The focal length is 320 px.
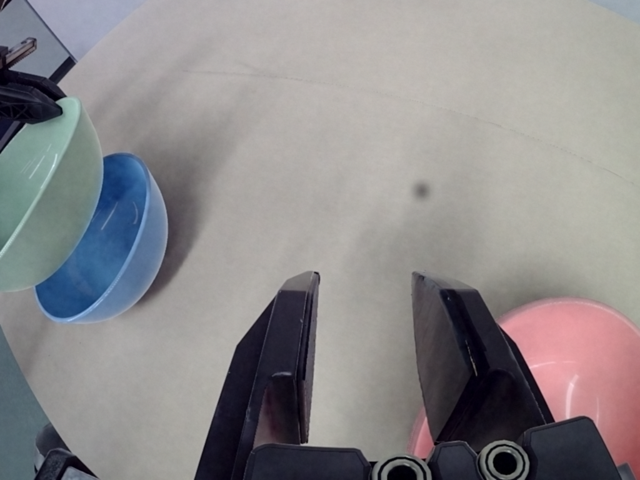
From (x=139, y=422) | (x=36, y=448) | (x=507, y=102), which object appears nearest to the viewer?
(x=139, y=422)

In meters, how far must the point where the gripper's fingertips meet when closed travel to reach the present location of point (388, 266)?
0.091

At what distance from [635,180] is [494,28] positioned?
8.87 inches

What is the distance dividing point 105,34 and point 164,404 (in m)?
1.548

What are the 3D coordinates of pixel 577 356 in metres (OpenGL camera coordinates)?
(0.137, -0.062, -0.125)

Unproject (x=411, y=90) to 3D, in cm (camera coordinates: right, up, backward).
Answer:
(7.8, 12.7, -24.9)

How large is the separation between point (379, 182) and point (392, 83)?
4.30 inches

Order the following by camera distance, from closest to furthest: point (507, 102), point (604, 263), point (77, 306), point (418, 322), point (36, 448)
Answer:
point (418, 322), point (604, 263), point (77, 306), point (507, 102), point (36, 448)

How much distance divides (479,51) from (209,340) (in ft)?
1.149

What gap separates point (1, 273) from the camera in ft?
0.332

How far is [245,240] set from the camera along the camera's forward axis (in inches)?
8.63

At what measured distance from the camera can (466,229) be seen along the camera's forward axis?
190mm

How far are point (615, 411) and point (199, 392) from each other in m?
0.246

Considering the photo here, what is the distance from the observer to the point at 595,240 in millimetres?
164

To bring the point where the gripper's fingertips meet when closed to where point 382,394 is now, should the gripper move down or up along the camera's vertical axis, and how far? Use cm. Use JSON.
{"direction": "down", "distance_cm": 7.0}

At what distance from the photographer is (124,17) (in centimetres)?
89.6

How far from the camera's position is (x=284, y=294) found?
7.2 centimetres

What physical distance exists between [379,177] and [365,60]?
14.3 cm

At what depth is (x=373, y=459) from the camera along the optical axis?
146 millimetres

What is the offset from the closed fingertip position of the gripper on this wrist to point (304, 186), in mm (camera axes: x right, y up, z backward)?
(-24, 53, -124)

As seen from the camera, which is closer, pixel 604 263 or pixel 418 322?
pixel 418 322

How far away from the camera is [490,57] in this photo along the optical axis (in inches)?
9.96

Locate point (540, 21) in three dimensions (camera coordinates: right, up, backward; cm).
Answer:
(27.5, 27.3, -27.1)

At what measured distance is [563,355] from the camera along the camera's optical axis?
131 millimetres

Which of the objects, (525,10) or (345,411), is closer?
(345,411)

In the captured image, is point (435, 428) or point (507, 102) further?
point (507, 102)

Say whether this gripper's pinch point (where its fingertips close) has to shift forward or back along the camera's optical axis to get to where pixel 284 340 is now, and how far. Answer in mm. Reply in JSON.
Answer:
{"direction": "back", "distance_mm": 45}
